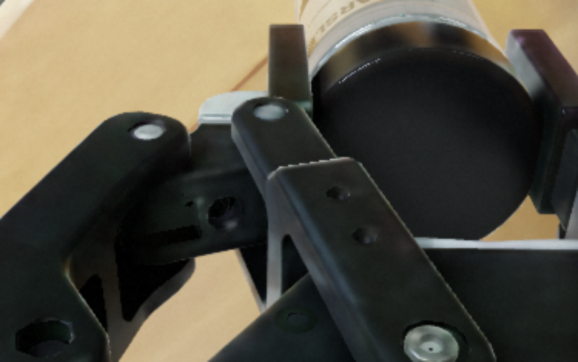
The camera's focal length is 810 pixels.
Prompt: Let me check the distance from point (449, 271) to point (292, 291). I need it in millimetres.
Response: around 19 millimetres

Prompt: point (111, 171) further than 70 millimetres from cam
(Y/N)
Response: Y

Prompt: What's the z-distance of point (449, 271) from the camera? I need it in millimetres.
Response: around 97 millimetres

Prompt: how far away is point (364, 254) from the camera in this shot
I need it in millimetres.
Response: around 89 millimetres

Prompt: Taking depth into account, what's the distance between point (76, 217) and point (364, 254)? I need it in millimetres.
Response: around 36 millimetres

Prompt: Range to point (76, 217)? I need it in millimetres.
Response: around 100 millimetres

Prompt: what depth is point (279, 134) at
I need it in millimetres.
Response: around 118 millimetres

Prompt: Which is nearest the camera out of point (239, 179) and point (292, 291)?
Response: point (292, 291)

